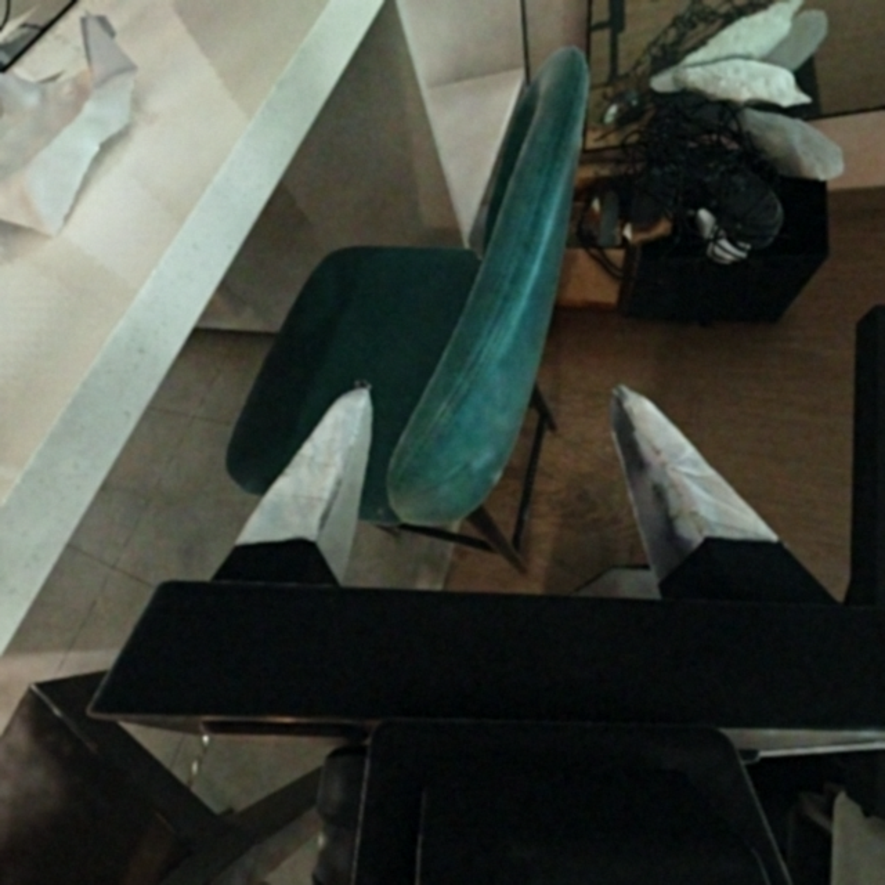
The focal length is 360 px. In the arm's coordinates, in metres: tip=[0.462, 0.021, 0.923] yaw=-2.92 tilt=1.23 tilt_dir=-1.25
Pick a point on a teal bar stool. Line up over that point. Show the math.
Teal bar stool: at (461, 380)
Going straight down, the gripper lands at: (552, 566)
Error right in the picture: about -0.019 m
Error up in the picture: about 0.035 m
Picture right, in the arm's axes = (cos(yaw), sin(yaw)) = (cos(-2.92), sin(-2.92)) = (-0.976, -0.220)
Picture up, in the arm's axes = (-sin(yaw), cos(yaw)) = (0.220, -0.976)
Move = error right * picture right + error up * picture up = -0.019 * (-0.976, -0.220) + 0.035 * (0.220, -0.976) = (0.026, -0.030) m
Goal = tip + move = (0.462, 0.021) + (0.026, -0.030) = (0.488, -0.009) m
Length of the move = sqrt(0.026^2 + (-0.030)^2) = 0.040 m
Lined up before moving (within 0.02 m)? 0.040 >= 0.02, so no
